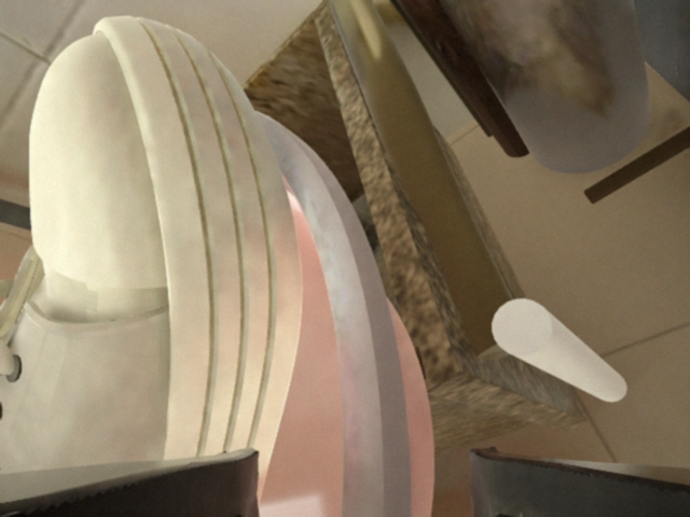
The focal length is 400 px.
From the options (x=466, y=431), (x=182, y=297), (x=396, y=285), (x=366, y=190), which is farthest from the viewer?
(x=466, y=431)

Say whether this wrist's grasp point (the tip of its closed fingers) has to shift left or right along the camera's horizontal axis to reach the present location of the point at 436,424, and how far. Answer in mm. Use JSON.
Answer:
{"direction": "right", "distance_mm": 55}

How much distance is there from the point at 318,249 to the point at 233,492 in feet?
0.171

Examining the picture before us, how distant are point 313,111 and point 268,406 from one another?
36.8cm

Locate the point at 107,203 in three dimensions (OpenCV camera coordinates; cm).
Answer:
(-5.1, -1.2, 8.7)

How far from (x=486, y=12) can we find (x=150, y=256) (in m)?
0.271

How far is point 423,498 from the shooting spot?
0.420ft

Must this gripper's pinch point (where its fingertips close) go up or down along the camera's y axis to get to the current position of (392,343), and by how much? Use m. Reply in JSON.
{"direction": "up", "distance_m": 0.027}

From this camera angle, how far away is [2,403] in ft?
0.322

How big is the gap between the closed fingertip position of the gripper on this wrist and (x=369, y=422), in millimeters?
17

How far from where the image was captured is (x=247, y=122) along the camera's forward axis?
0.102 m

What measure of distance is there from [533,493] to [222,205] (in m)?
0.081

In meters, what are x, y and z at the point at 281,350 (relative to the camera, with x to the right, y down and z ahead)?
(-0.018, 0.026, 0.115)

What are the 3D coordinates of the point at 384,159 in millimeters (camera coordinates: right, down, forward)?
(23, -58, 240)

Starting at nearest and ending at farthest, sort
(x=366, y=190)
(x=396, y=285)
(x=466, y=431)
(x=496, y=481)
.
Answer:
(x=496, y=481)
(x=396, y=285)
(x=366, y=190)
(x=466, y=431)

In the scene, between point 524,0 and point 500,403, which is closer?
point 500,403

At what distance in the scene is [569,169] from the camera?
1.317 feet

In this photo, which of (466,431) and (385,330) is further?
(466,431)

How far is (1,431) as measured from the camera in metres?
0.097

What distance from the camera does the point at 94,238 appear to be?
0.088 meters

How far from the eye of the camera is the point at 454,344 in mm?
178

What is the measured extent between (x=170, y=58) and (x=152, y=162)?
2.7 cm

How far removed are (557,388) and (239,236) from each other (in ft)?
0.956

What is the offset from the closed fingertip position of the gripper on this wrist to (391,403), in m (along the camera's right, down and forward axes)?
(0.005, -0.018, -0.005)

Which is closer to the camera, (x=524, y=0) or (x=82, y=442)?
(x=82, y=442)

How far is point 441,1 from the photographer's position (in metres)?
0.287

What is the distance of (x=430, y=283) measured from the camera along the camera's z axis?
0.193 metres
